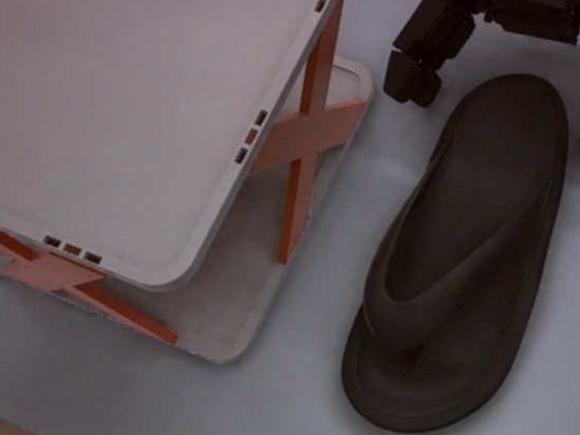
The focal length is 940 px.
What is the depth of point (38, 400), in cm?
67.3
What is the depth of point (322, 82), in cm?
61.4
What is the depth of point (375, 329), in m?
0.624
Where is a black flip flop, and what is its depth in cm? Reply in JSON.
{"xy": [437, 293], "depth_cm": 61.7}
